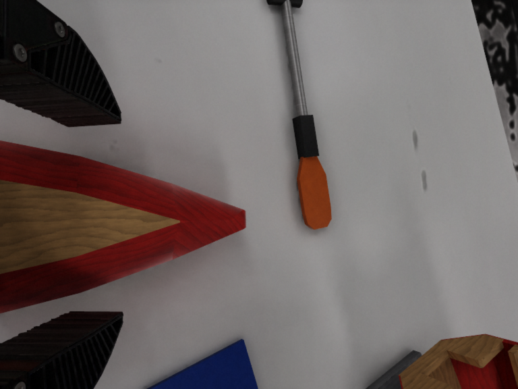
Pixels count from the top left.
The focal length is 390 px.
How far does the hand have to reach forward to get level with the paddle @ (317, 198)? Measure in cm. Looks like 10.4 centimetres.
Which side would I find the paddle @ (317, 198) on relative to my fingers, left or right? Right, no doubt.
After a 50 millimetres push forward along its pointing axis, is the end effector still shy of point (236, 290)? yes
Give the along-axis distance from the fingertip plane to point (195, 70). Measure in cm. That'd be 6.0 centimetres.
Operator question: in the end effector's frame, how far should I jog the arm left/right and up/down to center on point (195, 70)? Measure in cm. Move the gripper 2.5 centimetres right and 9.4 centimetres up.
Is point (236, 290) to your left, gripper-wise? no
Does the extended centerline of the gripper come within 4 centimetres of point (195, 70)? no
